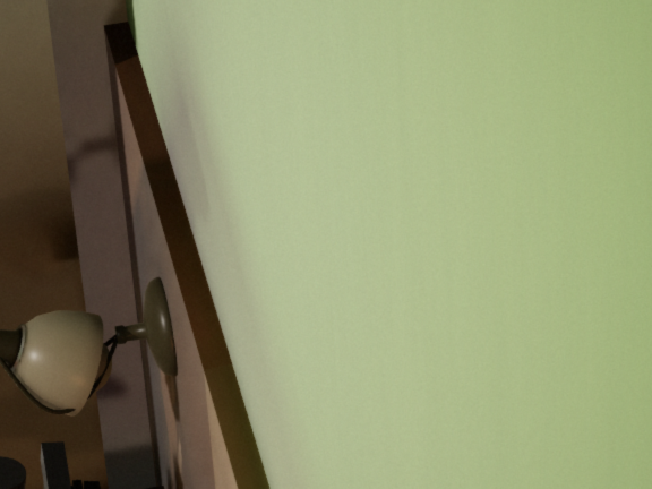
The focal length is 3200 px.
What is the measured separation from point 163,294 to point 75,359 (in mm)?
116

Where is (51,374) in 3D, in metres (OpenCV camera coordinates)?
(-0.288, 0.136, 3.356)

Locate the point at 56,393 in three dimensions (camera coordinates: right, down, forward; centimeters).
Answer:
(-28.4, 15.7, 336.6)

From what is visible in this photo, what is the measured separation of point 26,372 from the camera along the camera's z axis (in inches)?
132.54

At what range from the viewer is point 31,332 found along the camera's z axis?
11.062 ft

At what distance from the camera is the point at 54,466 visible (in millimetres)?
3486

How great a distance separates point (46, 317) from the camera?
11.101 ft

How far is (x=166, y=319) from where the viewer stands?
336.4 centimetres

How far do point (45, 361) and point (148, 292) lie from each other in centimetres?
13.4

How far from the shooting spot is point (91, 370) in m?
3.36

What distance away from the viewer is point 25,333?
132.88 inches

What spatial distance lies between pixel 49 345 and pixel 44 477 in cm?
19.9

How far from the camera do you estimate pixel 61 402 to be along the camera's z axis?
3.37 metres
